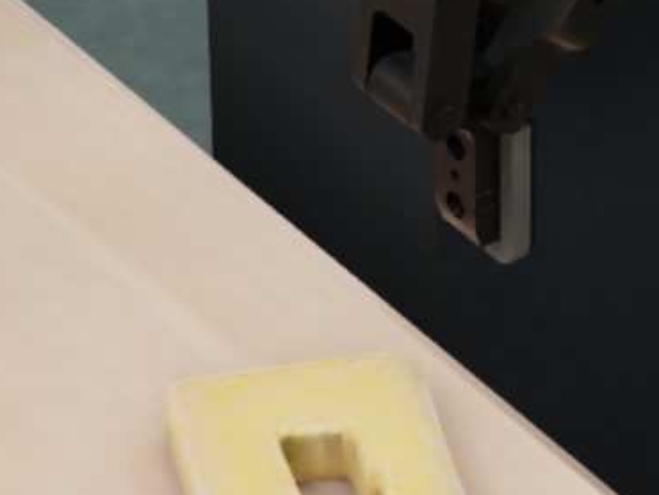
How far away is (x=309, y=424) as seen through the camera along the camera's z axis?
5.063 feet

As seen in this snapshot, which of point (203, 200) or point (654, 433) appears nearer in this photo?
point (203, 200)

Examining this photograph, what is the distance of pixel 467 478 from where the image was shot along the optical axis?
1554mm

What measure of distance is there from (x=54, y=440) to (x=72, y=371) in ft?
0.11

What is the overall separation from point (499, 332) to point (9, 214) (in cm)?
25.4

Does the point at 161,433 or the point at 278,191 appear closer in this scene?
the point at 161,433

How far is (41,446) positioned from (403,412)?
0.11 metres

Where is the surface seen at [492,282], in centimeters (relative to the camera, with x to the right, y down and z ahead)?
(5.7, 1.2, 184.0)

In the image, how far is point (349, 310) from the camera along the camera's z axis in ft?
5.32

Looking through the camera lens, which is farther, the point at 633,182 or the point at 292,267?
the point at 633,182

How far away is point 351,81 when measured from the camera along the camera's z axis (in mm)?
1821

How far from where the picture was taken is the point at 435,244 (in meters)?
1.81

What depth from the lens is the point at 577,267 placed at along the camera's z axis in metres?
1.86

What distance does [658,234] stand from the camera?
1.88 metres

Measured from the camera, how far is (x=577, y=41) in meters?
1.11

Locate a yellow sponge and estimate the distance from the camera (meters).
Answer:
(353, 412), 1.548 meters

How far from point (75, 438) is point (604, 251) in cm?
34.8

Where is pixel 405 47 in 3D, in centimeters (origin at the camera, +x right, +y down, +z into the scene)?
(1.6, -4.3, 111.3)
